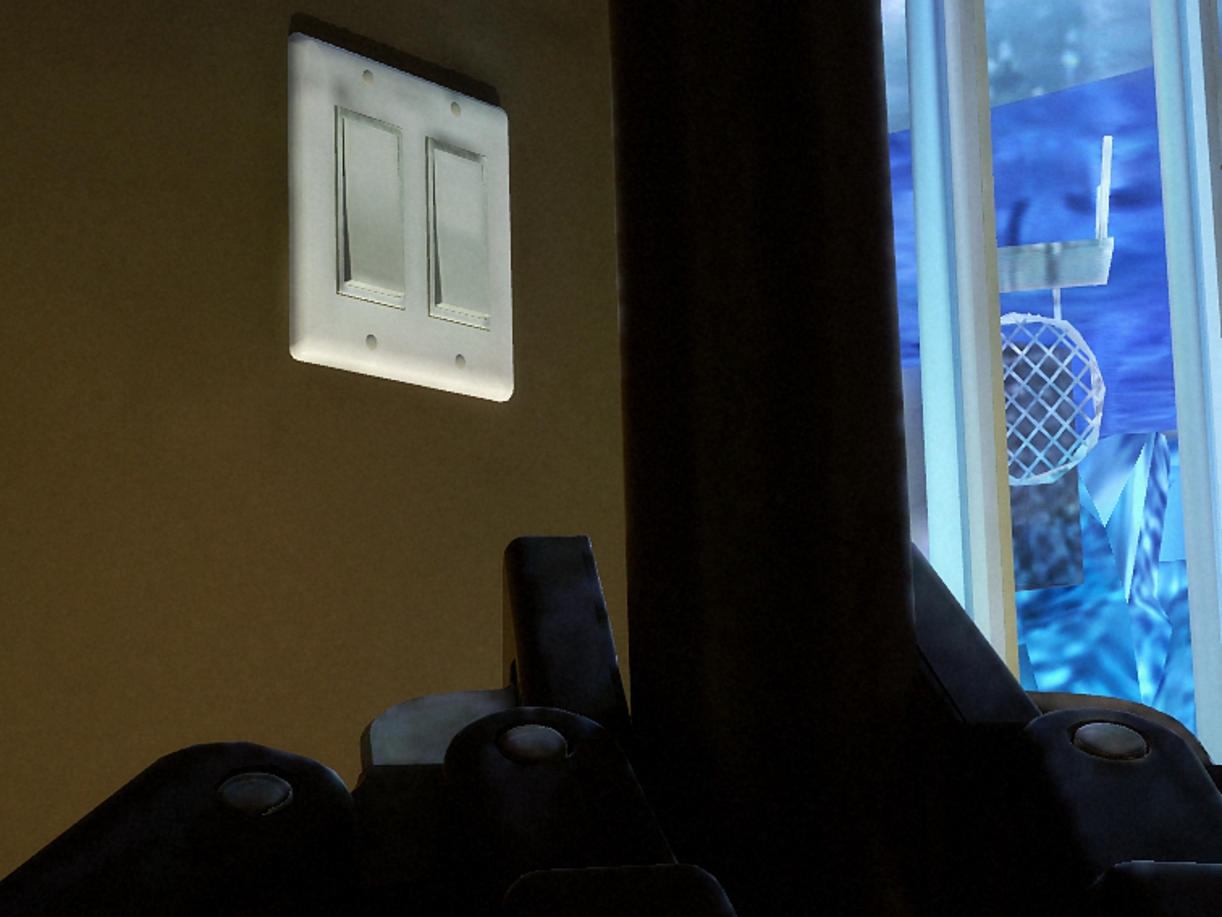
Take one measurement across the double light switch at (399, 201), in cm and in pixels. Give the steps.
Physical span: about 11.4 cm
Edge pixels: (398, 69), (401, 381)
Span in the image = sqrt((401 - 398)^2 + (381 - 69)^2) = 312 px
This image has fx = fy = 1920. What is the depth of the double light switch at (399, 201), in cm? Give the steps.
Depth = focal length * physical span / span in the image = 1920 * 11.4 / 312 = 70.2 cm
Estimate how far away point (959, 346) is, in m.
1.039
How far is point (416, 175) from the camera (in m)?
0.697
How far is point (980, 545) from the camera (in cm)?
102.1
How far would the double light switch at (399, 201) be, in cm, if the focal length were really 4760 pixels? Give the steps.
Depth = focal length * physical span / span in the image = 4760 * 11.4 / 312 = 173.9 cm
